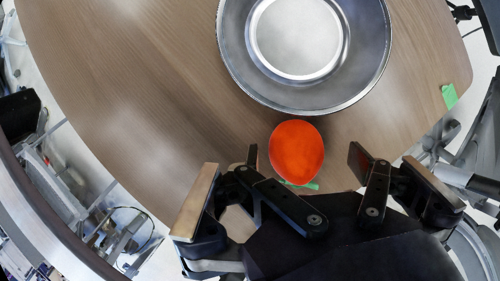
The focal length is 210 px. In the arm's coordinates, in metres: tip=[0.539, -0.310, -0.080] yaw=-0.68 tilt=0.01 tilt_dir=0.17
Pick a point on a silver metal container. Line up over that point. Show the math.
Silver metal container: pixel (324, 28)
Where the gripper would land: (300, 140)
Gap right in the image ≈ 0.019 m
Gap up in the image ≈ 0.102 m
Image right, in the arm's axes = (cos(yaw), sin(yaw)) = (cos(-0.68), sin(-0.68)) = (0.778, -0.629)
Image up, in the arm's axes = (-sin(yaw), cos(yaw)) = (0.629, 0.778)
Move = gap right × image right + gap up × image up = 0.019 × (0.778, -0.629) + 0.102 × (0.629, 0.778) = (0.079, 0.067) m
Goal = tip + move = (0.539, -0.310) + (0.079, 0.067) = (0.618, -0.243) m
Distance to move = √(0.079² + 0.067²) = 0.104 m
Already lined up (within 0.02 m)? 0.104 ≥ 0.02, so no
